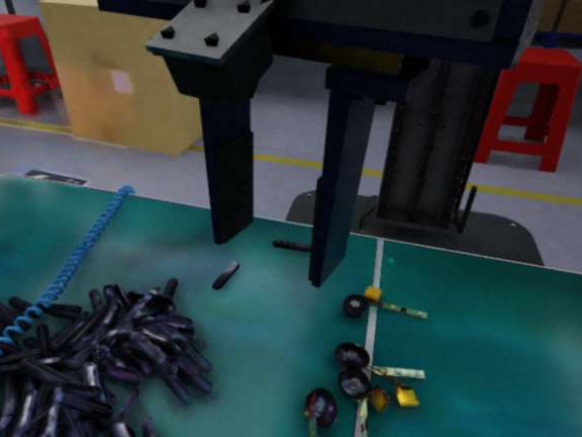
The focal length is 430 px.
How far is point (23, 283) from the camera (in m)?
0.276
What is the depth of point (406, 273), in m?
0.288
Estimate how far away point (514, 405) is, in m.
0.210
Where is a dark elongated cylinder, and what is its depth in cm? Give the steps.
Location: (186, 346)
Endpoints: (172, 332), (211, 371)
Apparent span = sqrt((211 - 172)**2 + (371 - 332)**2) = 55 px
True span ~ 2.8 cm
Depth = focal length * true span / apparent span = 430 * 2.8 / 55 = 21.9 cm
